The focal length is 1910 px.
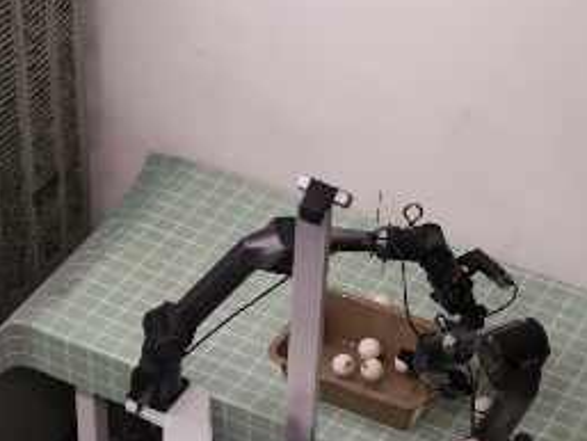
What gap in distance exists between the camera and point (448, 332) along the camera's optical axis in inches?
120.49

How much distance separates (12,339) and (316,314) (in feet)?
2.714

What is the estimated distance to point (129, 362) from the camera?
349.8 cm

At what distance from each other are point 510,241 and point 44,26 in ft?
3.239

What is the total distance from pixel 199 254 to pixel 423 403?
25.98 inches

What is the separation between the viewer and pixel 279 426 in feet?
11.130

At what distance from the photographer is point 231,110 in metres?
3.875

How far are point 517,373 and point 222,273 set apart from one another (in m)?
0.599

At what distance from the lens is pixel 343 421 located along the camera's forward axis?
133.36 inches

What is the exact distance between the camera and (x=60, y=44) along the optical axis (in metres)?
3.724

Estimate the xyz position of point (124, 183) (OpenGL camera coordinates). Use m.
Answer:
(-0.367, 0.079, -4.138)

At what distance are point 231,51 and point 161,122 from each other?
0.925 feet

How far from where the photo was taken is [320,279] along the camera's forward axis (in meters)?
2.973

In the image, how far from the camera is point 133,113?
400.9 cm

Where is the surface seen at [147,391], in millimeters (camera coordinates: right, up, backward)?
(-254, -298, -3316)

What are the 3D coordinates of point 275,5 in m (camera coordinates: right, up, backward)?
(-0.035, 0.413, -3.675)

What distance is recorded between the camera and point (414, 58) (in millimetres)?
3587
